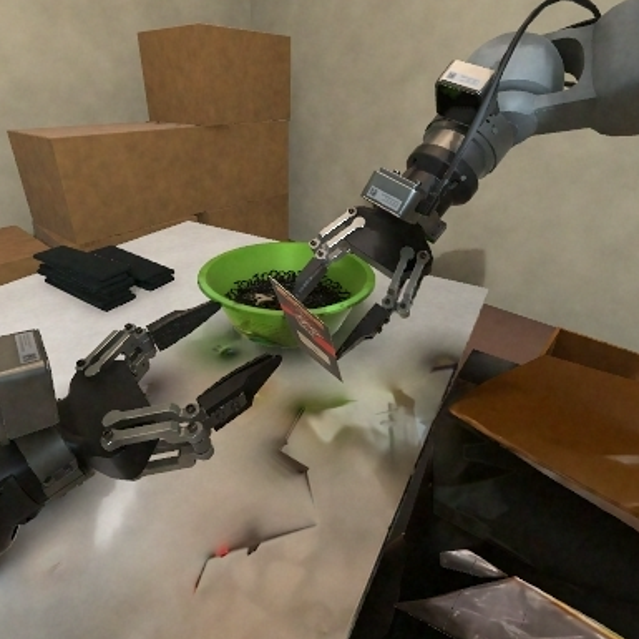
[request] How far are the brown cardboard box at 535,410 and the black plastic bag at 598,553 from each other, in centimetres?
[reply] 13.2 centimeters
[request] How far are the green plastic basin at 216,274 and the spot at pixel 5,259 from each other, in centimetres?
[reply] 105.9 centimeters
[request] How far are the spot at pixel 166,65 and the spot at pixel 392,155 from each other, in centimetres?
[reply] 117.3 centimeters
